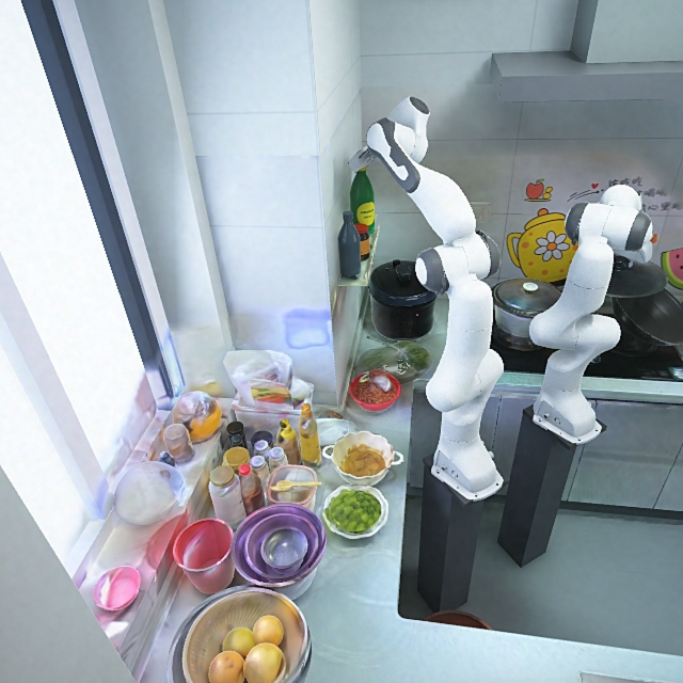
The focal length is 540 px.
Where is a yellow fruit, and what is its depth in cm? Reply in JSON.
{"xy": [256, 663], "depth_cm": 109.0}
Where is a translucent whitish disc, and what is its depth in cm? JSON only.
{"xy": [139, 493], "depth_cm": 140.1}
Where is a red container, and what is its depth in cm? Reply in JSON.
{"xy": [202, 552], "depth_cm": 143.2}
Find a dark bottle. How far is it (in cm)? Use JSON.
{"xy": [347, 266], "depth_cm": 168.6}
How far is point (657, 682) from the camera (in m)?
1.16
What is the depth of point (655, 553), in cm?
224.2
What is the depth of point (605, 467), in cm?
218.1
